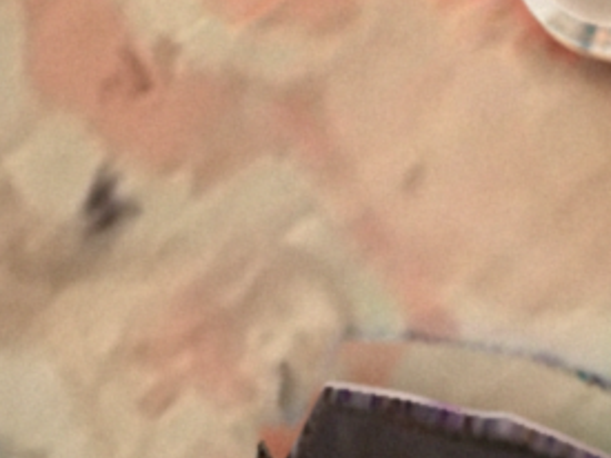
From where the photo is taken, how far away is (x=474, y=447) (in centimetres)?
22.8

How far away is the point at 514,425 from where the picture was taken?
0.748 feet

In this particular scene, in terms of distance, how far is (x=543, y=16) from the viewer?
0.747 feet

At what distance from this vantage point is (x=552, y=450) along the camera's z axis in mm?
226

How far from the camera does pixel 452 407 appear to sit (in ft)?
0.756

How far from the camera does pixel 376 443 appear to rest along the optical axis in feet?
0.760

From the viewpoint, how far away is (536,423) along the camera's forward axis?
228mm
